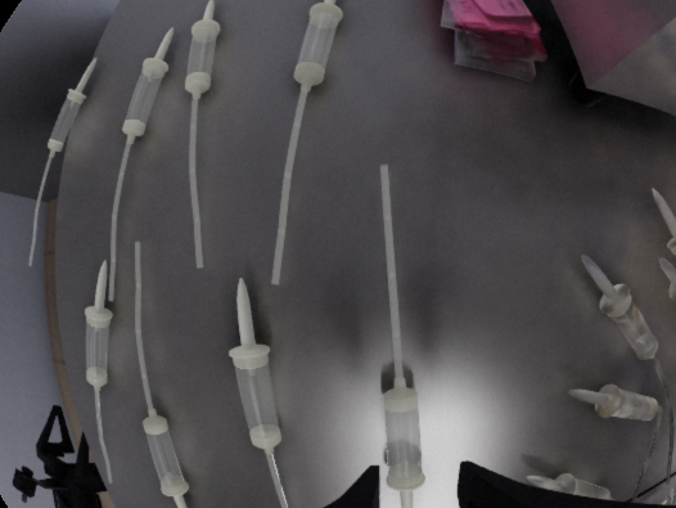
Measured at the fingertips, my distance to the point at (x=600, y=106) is 20.2 cm.
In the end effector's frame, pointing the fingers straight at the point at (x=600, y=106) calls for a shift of 11.3 cm right and 16.2 cm up.
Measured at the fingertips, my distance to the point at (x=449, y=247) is 9.0 cm.
